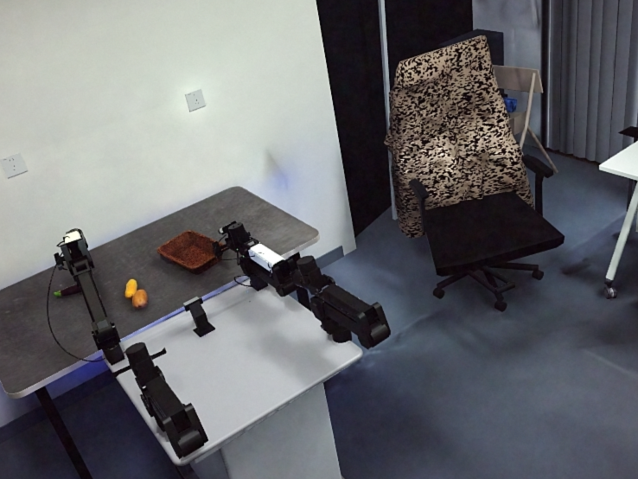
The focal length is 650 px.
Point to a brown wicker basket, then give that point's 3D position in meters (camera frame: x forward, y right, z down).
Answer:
[192, 242], at (2.947, -0.573, 0.014)

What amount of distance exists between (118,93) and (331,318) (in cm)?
151.8

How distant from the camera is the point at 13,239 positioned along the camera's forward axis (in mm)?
2865

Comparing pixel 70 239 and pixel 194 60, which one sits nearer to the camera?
pixel 70 239

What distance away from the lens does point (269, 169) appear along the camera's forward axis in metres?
3.524

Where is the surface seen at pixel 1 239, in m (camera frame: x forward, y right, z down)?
(2.836, -1.382, 0.002)

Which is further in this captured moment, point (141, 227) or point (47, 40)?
point (141, 227)

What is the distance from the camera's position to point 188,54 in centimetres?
304.3

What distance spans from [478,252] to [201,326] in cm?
140.3

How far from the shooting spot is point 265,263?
2382 millimetres

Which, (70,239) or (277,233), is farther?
(277,233)

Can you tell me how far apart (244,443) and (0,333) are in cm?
119.7

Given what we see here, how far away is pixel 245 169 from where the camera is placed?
11.285ft

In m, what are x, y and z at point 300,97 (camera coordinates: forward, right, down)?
(3.485, -0.100, -0.762)

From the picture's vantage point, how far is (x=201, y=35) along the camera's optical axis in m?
3.051

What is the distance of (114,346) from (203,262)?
549 millimetres

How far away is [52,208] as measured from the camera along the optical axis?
291.8cm

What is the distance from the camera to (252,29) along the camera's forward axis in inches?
125.59
